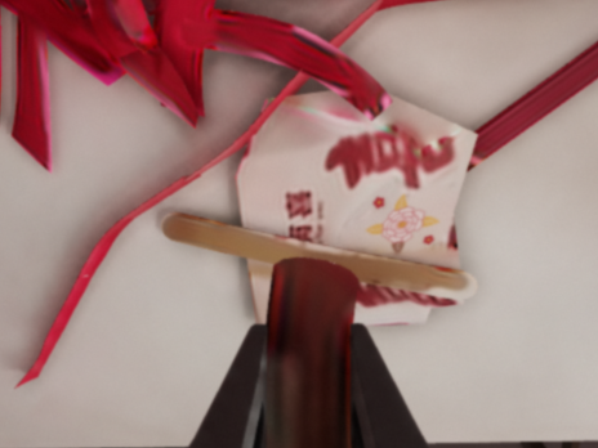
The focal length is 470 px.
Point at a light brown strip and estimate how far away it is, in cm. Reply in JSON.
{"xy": [434, 285], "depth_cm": 21.6}
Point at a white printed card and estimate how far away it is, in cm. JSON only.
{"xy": [313, 164], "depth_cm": 21.0}
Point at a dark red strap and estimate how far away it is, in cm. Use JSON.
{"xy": [588, 61], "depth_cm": 20.6}
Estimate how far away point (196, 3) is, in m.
0.183
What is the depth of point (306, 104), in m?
0.204
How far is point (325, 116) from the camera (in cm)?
20.5
